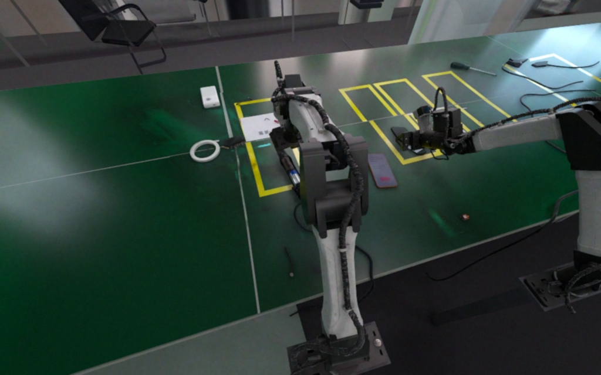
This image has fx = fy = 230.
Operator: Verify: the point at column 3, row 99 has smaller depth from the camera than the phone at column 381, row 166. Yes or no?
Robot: no
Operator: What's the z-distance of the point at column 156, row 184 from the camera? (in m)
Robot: 0.757
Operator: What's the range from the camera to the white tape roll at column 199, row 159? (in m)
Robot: 0.815
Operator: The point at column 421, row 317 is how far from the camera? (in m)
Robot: 1.136
